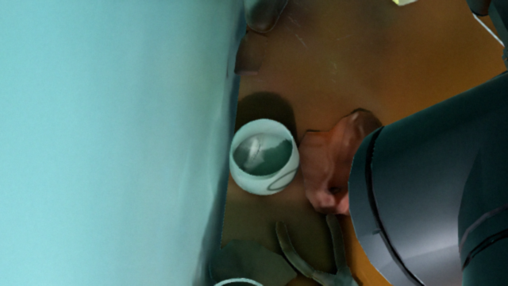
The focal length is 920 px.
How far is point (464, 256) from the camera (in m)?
0.33
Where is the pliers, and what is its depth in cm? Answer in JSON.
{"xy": [295, 259], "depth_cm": 76.7}
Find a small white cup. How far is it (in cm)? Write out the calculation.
Position in the image: (266, 147)
Edge pixels: (264, 119), (264, 194)
Size in pixels = 194 − 119 = 75 px
Physical size ≈ 6.6 cm
Distance from the camera = focal length × physical size / size in pixels = 920 × 6.6 / 75 = 81.0 cm
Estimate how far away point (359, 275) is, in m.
0.77
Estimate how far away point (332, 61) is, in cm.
85.8
